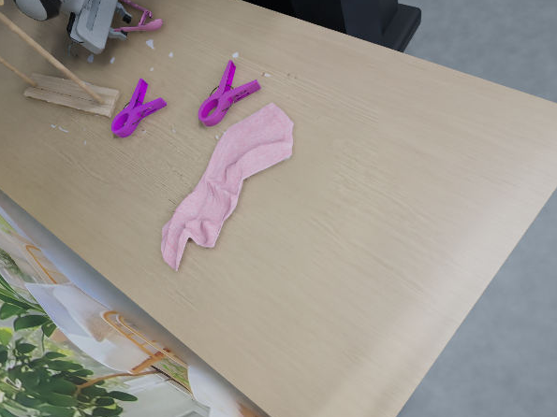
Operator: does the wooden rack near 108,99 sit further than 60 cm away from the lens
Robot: Yes
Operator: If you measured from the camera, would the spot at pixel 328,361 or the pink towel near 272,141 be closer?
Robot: spot at pixel 328,361
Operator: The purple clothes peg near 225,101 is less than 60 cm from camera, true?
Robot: No
